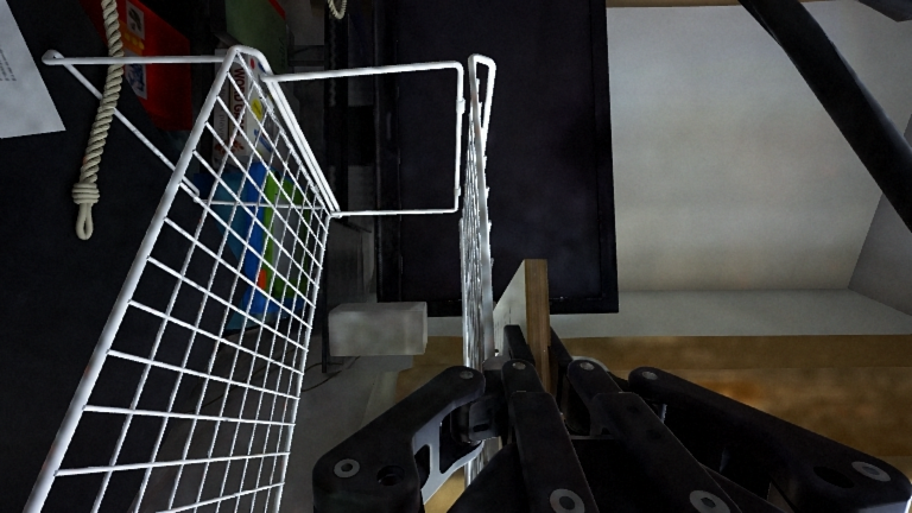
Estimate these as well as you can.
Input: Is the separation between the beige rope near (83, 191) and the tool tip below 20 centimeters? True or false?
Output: false
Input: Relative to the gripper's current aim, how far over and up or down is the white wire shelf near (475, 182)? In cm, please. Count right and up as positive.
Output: (-1.5, 7.6)
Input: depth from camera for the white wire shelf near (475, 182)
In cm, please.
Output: 30.8
